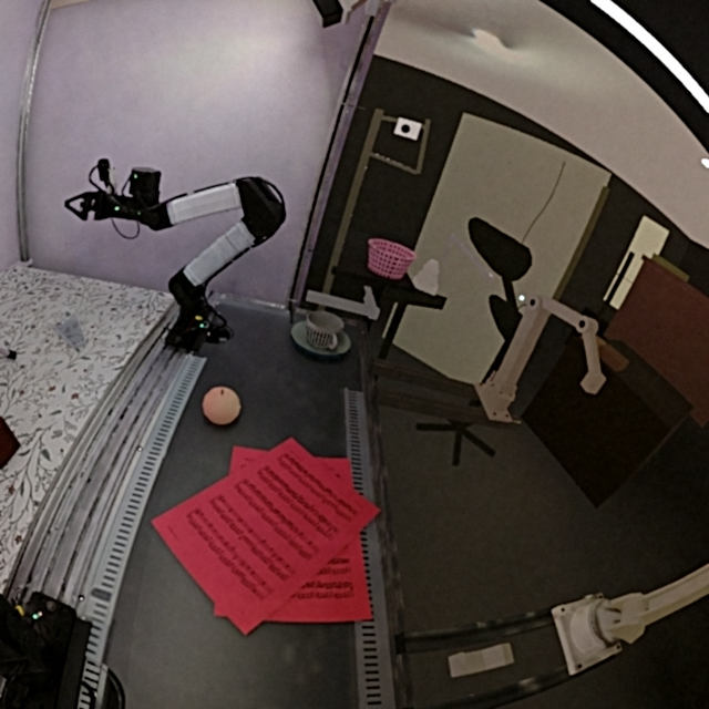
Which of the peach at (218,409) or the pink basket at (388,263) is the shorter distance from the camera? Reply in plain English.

Pretty sure it's the peach.

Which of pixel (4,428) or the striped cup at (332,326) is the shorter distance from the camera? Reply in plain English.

Pretty sure it's pixel (4,428).

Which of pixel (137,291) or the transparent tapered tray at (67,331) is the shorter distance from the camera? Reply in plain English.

Pretty sure it's the transparent tapered tray at (67,331).

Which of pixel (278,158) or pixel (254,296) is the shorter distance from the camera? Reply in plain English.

Pretty sure it's pixel (278,158).

